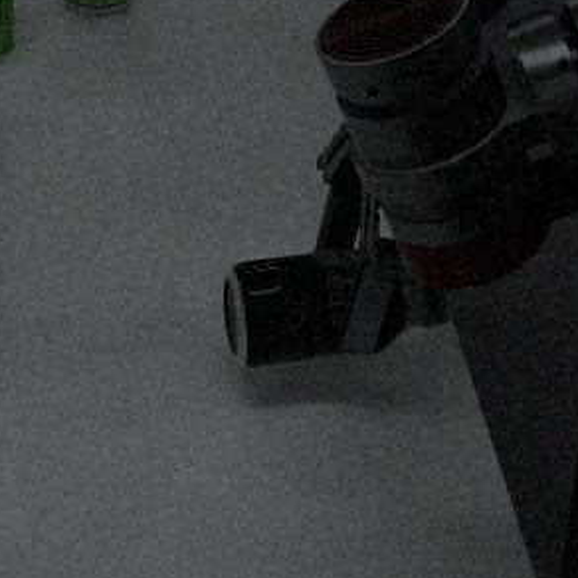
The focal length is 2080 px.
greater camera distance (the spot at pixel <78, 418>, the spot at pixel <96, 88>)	The spot at pixel <96, 88>
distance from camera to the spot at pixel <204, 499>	120 cm
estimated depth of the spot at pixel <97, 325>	134 cm
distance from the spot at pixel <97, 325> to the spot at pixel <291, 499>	21 cm
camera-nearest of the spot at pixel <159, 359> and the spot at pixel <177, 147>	The spot at pixel <159, 359>
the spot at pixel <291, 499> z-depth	120 cm
